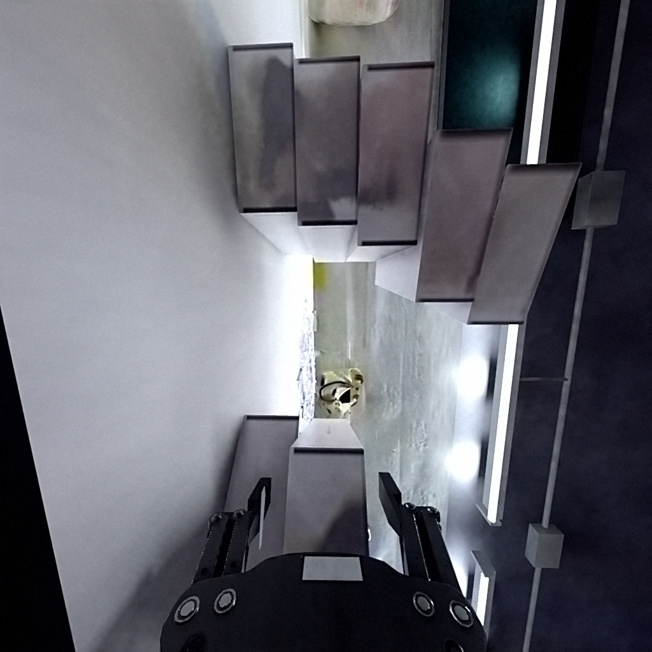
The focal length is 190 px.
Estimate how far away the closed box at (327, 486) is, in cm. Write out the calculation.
Actual span ≈ 5.0 cm
Endpoints: (287, 486), (366, 487)
Span in the image = sqrt((366 - 287)^2 + (487 - 486)^2) = 79 px
Distance from the camera = focal length * actual span / span in the image = 190 * 5.0 / 79 = 12.0 cm
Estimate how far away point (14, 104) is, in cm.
4.8
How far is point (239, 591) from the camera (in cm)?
6.1
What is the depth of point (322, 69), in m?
0.14
